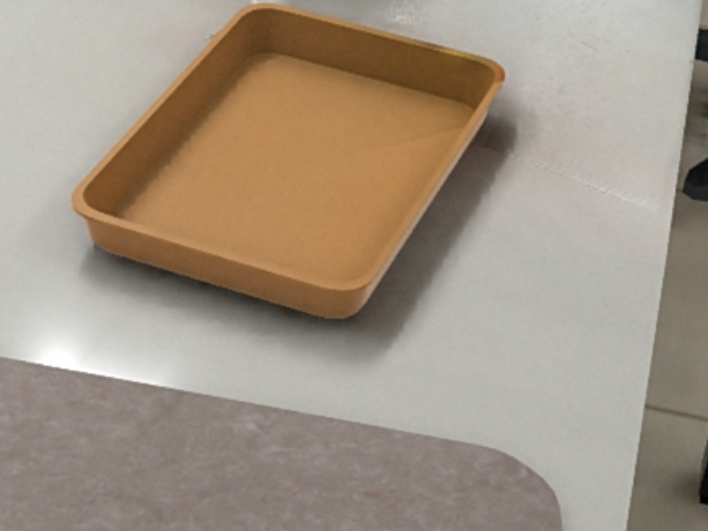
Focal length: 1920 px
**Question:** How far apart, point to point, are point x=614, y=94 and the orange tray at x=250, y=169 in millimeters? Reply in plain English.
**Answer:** The orange tray at x=250, y=169 lies at a distance from point x=614, y=94 of about 216 mm.

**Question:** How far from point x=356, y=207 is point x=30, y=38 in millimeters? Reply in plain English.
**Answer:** The distance from point x=30, y=38 to point x=356, y=207 is 231 mm.

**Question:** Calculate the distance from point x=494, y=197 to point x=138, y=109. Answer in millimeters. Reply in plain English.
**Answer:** The 3D distance between point x=494, y=197 and point x=138, y=109 comes to 192 mm.

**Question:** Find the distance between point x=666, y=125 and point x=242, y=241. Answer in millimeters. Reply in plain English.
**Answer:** A straight line from point x=666, y=125 to point x=242, y=241 would be 254 mm long.

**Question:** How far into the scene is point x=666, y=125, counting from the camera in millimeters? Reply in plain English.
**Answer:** The depth at point x=666, y=125 is 1021 mm.

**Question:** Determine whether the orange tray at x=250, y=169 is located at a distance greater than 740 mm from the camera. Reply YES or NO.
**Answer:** YES

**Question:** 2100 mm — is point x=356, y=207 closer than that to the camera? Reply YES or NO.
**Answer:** YES

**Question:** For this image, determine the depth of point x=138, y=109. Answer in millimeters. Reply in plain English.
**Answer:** Relative to the camera, point x=138, y=109 sits at a depth of 997 mm.

